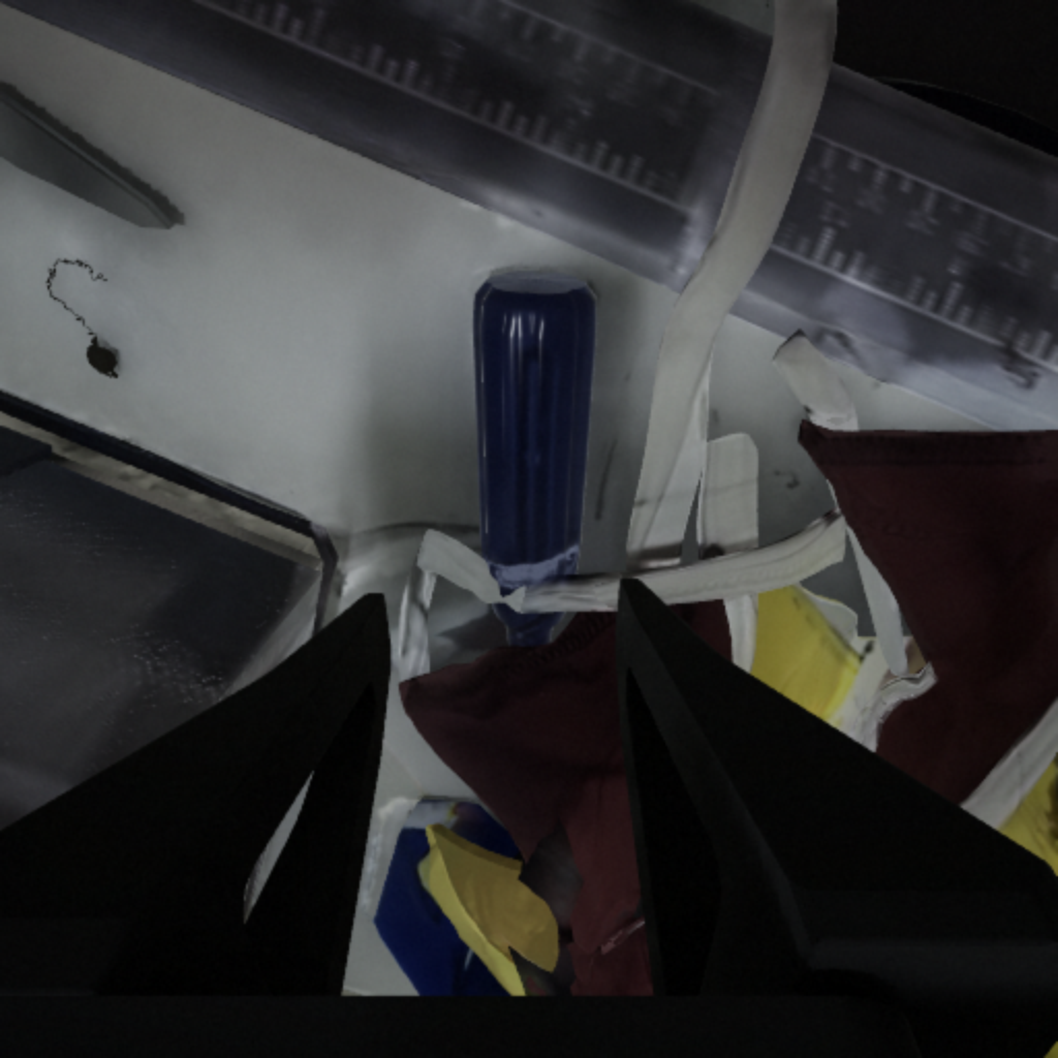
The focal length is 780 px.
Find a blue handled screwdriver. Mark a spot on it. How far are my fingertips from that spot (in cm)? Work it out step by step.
Where the fingertips would meet: pixel (501, 615), depth ≈ 12.8 cm
Blue handled screwdriver: pixel (523, 368), depth ≈ 14.0 cm
Forward = object depth − fingertip depth = 14.0 − 12.8 = 1.2 cm
Right of the fingertips ≈ 0.4 cm
Down from the fingertips ≈ -4.3 cm
Straight-line distance = √(forward² + right² + down²) = √(1.2² + 0.4² + (-4.3)²) = 4.5 cm
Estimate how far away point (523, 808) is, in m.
0.193
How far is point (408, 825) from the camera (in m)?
0.226
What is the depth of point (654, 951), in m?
0.101
